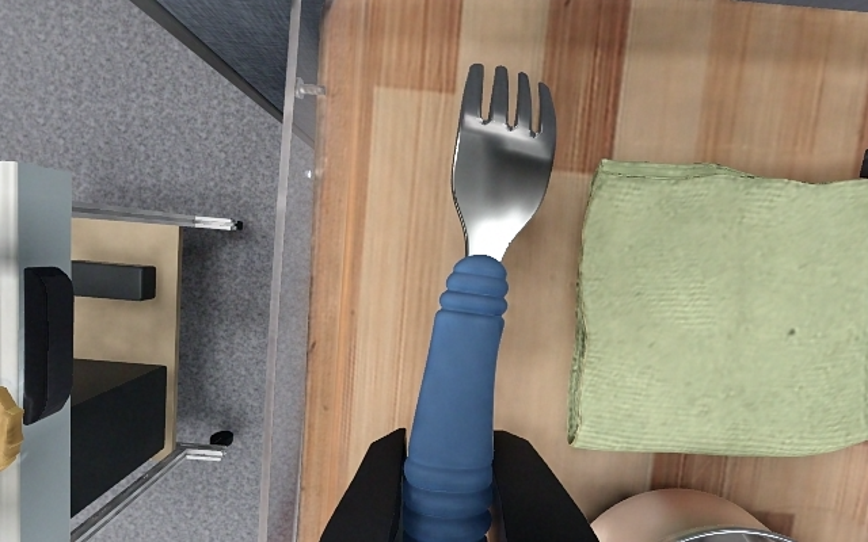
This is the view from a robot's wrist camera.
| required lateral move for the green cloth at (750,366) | Right |
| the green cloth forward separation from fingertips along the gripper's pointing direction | 0.027 meters |
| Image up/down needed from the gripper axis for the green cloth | Up |
